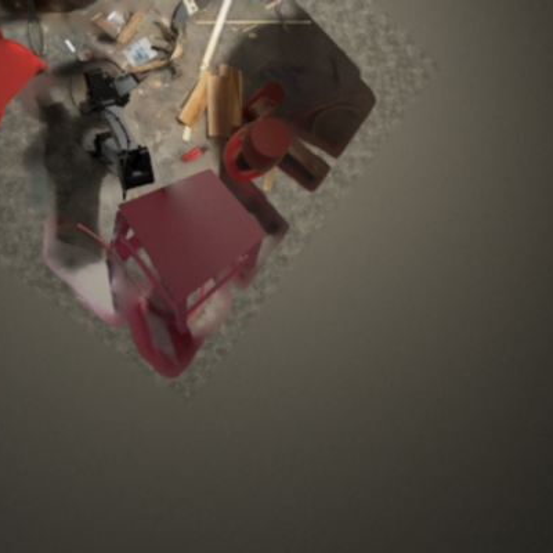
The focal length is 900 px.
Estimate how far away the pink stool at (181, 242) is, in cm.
295.2
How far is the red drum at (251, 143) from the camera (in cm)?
305.3
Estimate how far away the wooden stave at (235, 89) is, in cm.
325.3
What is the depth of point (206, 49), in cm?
314.1
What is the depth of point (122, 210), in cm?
268.6
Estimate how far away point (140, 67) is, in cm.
302.4
